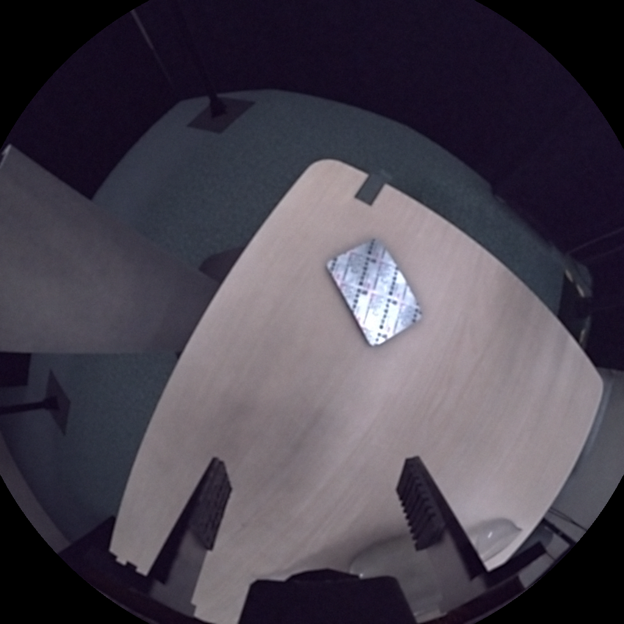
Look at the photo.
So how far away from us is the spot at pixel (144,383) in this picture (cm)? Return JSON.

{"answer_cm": 85}

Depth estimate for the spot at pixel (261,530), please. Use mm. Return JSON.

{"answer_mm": 188}

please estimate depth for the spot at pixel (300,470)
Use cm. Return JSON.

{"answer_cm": 20}

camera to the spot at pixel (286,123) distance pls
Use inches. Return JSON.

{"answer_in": 39}

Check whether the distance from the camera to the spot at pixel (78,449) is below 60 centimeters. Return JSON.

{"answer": false}

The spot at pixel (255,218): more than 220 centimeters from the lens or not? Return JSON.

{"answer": false}

